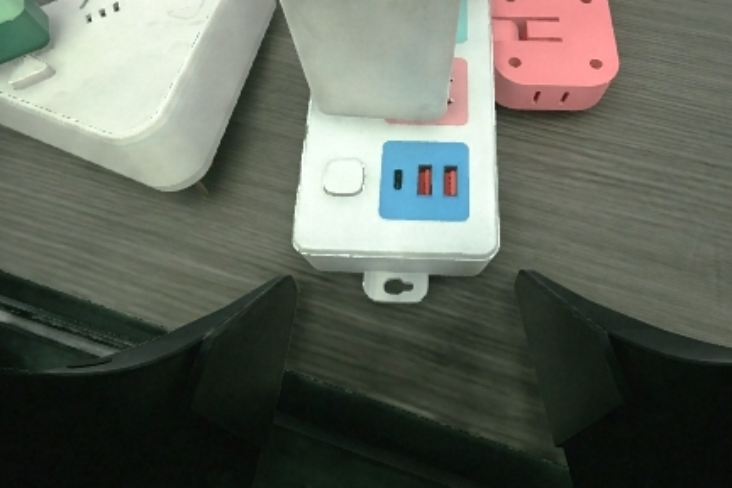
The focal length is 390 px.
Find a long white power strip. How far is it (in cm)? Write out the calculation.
Position in the image: (351, 165)
Edges: (303, 146), (496, 139)
Size in pixels = sqrt((496 - 303)^2 + (146 - 139)^2) = 193 px
Real size: about 7.7 cm
Distance from the camera = focal length * real size / size in pixels = 390 * 7.7 / 193 = 15.6 cm
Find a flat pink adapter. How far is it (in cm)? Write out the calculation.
Position in the image: (549, 55)
Edges: (493, 44), (616, 44)
Size in pixels = 616 - 493 = 123 px
Real size: about 5.5 cm
Distance from the camera = focal length * real size / size in pixels = 390 * 5.5 / 123 = 17.4 cm
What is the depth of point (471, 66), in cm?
16.6
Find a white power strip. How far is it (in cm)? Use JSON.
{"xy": [153, 33], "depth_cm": 16.0}
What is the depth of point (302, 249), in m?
0.145
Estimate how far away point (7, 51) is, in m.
0.157
